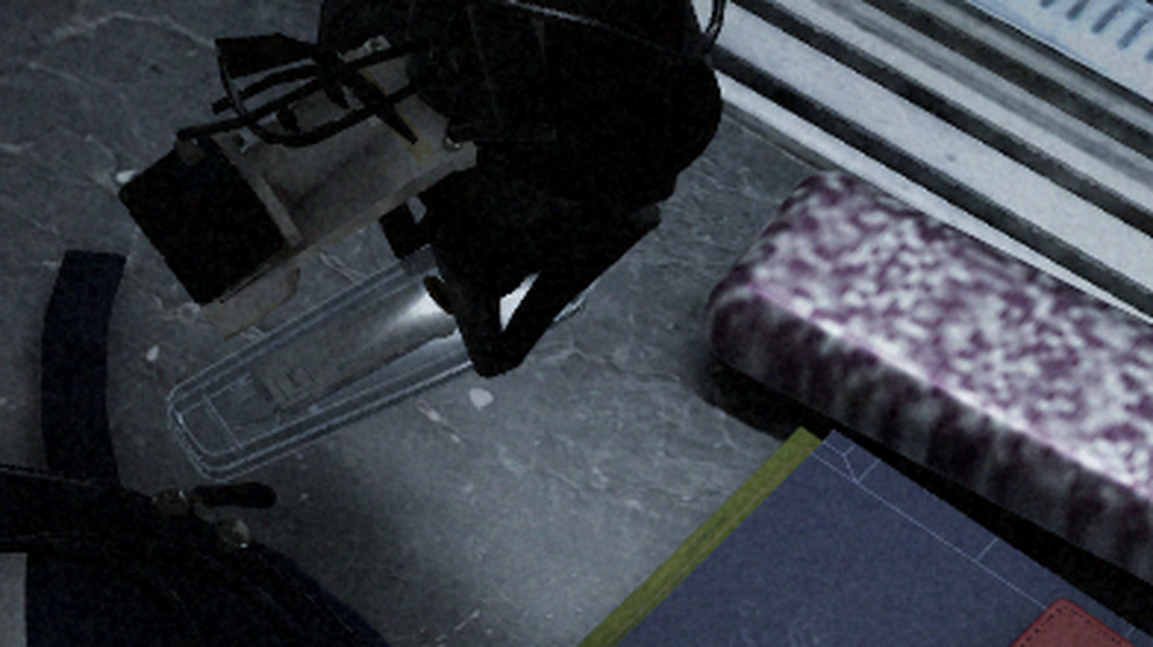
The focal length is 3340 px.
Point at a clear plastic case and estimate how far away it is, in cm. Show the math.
Pixel: (289, 389)
Opposite edges: (290, 320), (344, 428)
Size in pixels = sqrt((344 - 290)**2 + (428 - 320)**2) = 121 px
True size ~ 3.8 cm
Distance = focal length * true size / size in pixels = 3340 * 3.8 / 121 = 104.9 cm
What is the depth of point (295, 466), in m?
1.09
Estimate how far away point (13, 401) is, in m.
1.11
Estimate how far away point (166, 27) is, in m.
1.21
